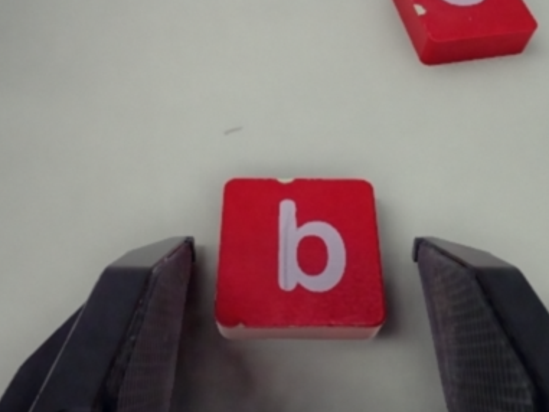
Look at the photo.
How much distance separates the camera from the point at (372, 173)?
0.120 m
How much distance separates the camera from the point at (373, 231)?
0.103 m
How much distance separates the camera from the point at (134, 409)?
0.065 m
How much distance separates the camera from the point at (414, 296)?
0.106 m
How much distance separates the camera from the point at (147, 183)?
0.119 m
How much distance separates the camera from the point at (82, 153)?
0.123 m
